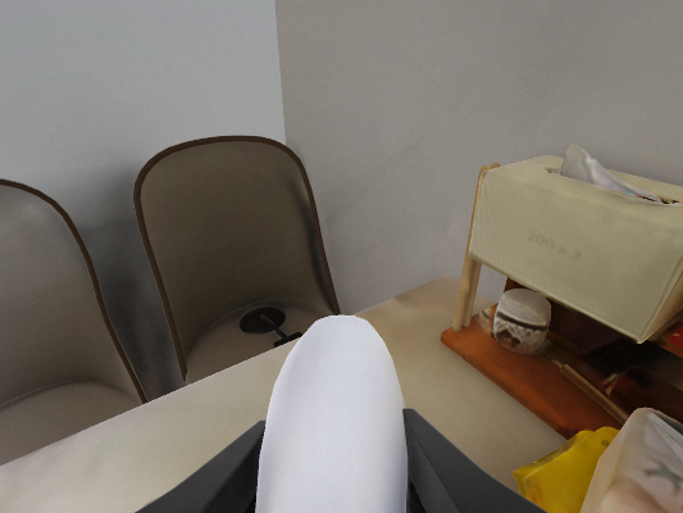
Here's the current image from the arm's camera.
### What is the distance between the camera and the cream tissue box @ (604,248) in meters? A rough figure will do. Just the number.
0.32

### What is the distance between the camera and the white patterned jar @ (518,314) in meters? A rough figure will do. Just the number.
0.47

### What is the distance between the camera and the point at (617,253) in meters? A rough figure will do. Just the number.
0.32

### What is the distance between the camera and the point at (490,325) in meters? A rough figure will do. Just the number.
0.55

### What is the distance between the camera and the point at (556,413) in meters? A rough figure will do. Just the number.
0.42

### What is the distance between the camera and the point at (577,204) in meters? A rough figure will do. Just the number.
0.34

